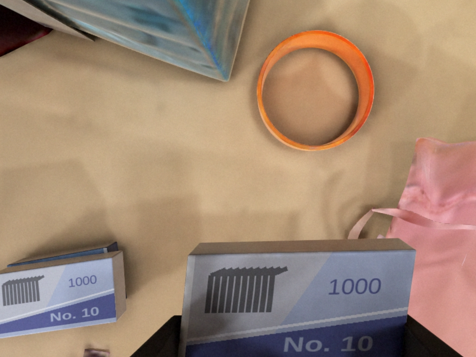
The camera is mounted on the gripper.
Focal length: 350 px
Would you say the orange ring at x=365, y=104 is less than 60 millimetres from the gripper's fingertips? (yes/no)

No

